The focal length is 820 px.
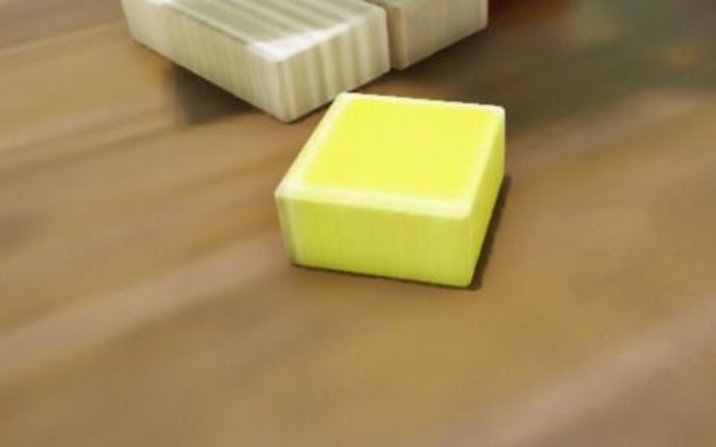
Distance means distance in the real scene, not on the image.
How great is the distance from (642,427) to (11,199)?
0.12 metres

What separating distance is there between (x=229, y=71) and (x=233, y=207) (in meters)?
0.04

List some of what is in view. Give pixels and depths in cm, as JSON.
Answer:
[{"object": "light striped wood block", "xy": [247, 11], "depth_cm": 17.4}, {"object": "small yellow block", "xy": [366, 189], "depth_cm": 12.1}]

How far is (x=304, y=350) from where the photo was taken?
11.7cm

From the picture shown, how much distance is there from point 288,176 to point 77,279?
3.8 cm

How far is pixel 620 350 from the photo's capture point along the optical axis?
11.0 centimetres

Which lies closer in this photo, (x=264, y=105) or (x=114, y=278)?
(x=114, y=278)

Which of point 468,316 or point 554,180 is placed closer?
point 468,316

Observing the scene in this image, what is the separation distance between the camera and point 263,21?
0.557 ft

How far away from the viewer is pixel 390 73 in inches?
7.04

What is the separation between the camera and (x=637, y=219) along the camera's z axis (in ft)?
0.43

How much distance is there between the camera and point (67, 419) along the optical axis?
11.1cm

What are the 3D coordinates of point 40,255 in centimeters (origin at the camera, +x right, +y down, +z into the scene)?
(-5.2, 0.5, 14.0)

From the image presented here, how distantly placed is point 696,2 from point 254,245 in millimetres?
128

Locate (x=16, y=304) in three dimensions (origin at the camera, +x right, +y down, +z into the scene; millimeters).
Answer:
(-52, 13, 131)

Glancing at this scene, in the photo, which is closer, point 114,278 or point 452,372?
point 452,372

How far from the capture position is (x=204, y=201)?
5.81 inches

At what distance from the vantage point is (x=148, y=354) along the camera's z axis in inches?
4.69
